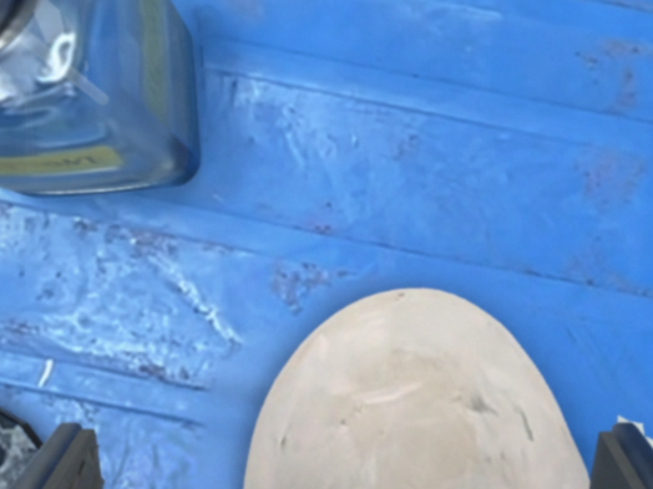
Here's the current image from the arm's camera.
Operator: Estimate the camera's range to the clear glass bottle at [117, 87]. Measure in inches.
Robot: About 5.3 inches
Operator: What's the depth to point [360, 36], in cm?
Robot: About 21.3 centimetres
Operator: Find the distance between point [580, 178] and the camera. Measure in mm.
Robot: About 208 millimetres
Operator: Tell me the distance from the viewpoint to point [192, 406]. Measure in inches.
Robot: About 8.1 inches
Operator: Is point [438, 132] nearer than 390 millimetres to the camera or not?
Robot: Yep
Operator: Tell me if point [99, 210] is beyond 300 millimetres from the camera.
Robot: Nope
